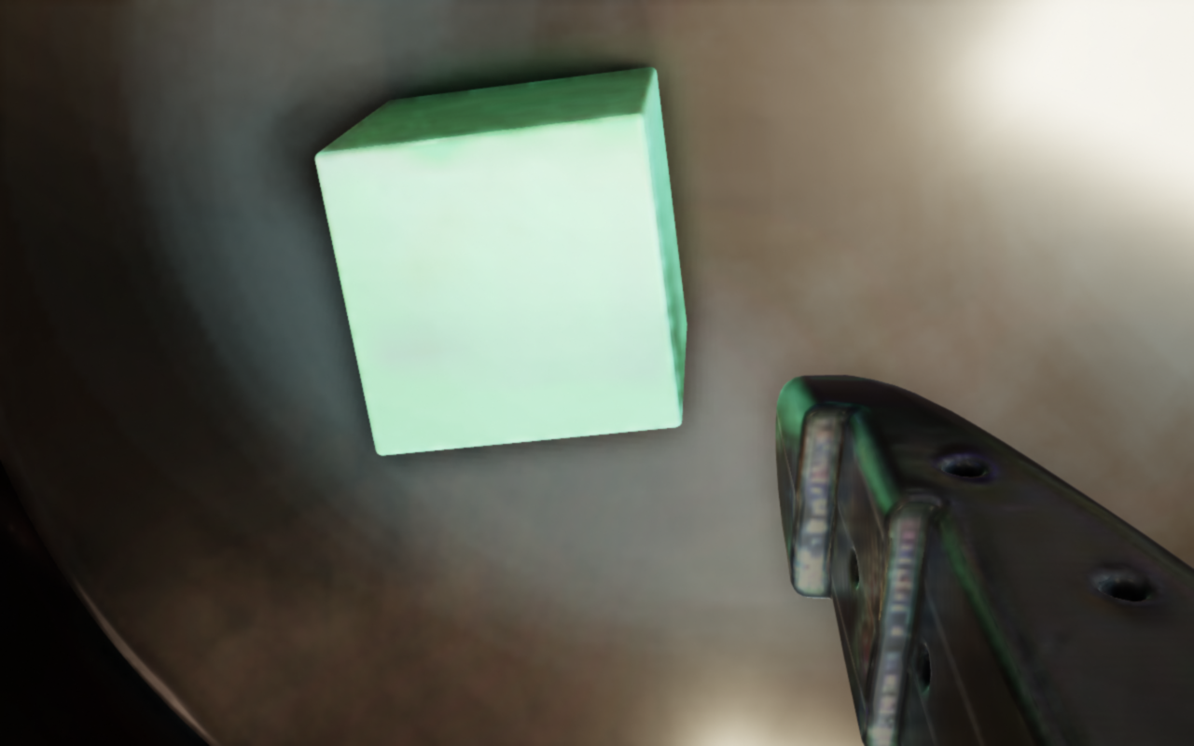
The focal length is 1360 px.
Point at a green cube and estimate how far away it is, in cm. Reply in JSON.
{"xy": [562, 228], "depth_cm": 8.1}
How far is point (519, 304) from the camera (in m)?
0.083
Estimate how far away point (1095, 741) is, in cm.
4.2
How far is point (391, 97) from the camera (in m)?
0.100
